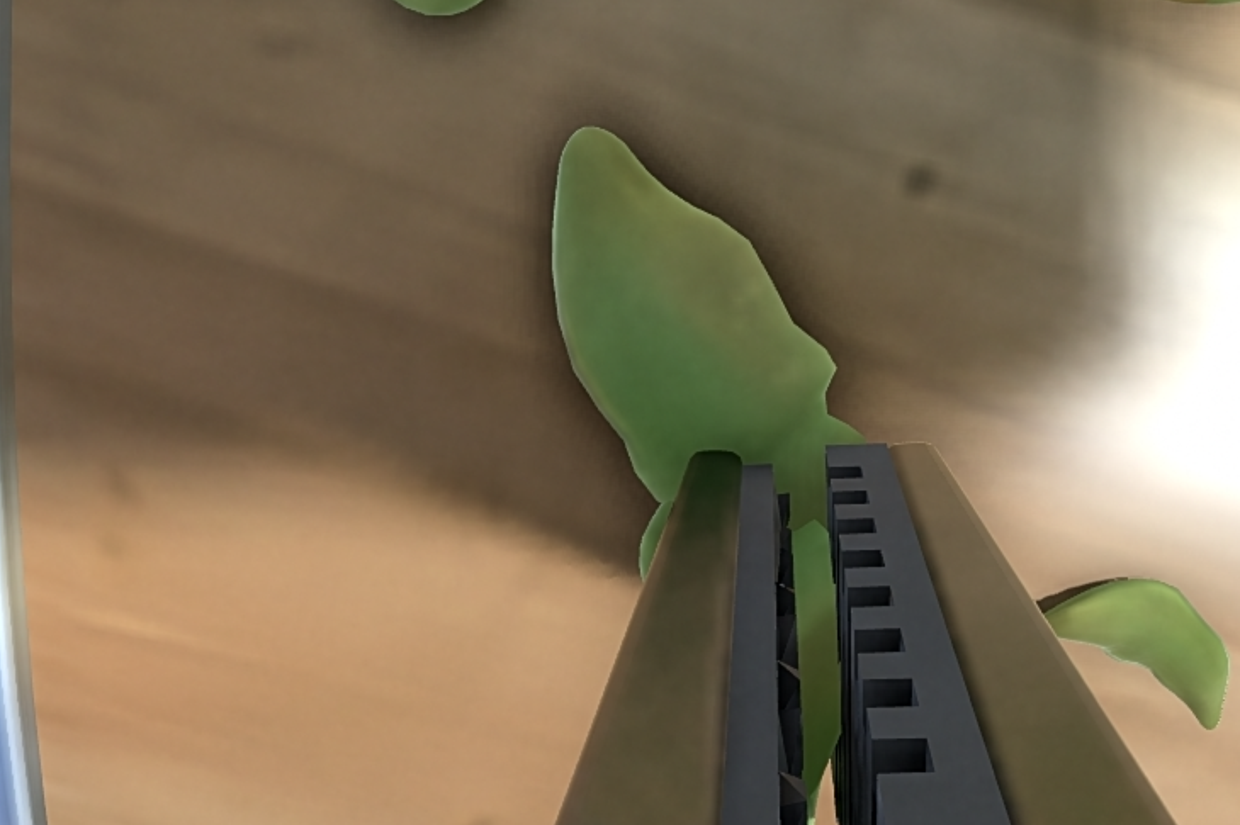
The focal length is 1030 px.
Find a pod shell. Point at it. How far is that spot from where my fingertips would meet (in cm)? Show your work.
Where the fingertips would meet: at (816, 606), depth ≈ 7.2 cm
Pod shell: at (663, 301), depth ≈ 6.6 cm
Ahead = object depth − fingertip depth = 6.6 − 7.2 = -0.6 cm
Right of the fingertips ≈ -1.0 cm
Down from the fingertips ≈ -2.0 cm
Total distance = √(ahead² + right² + down²) = √((-0.6)² + (-1.0)² + (-2.0)²) = 2.3 cm
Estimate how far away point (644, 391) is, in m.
0.069
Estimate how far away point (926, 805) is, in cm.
3.4
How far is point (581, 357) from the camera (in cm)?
7.2
